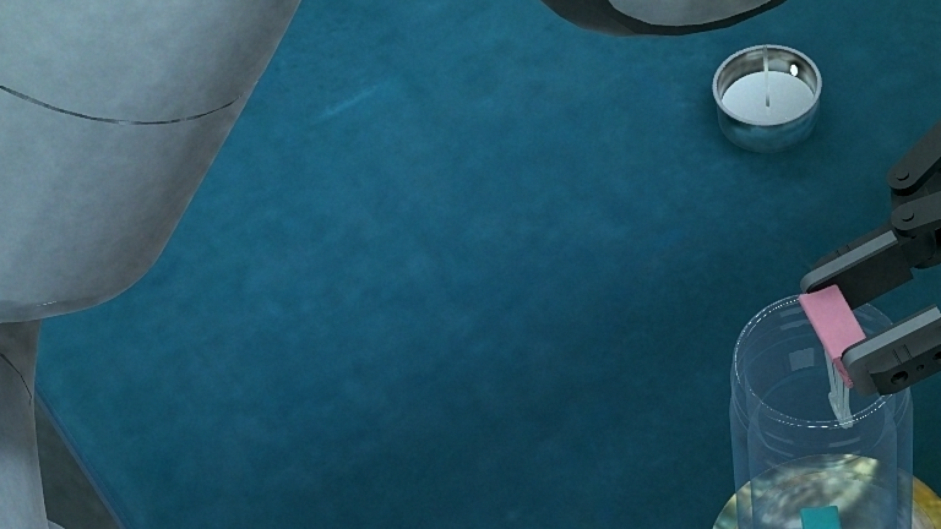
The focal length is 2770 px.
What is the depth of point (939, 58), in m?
1.318
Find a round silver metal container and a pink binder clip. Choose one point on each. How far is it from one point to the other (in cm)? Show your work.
Round silver metal container: pixel (761, 83), depth ≈ 131.2 cm
Pink binder clip: pixel (826, 303), depth ≈ 97.7 cm
Gap across the image ≈ 10.0 cm
Depth gap = 131.2 - 97.7 = 33.5 cm
Straight-line distance = √(gap across the image² + depth gap²) = √(10.0² + 33.5²) = 35.0 cm
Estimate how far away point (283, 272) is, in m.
1.282
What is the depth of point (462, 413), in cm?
121.8
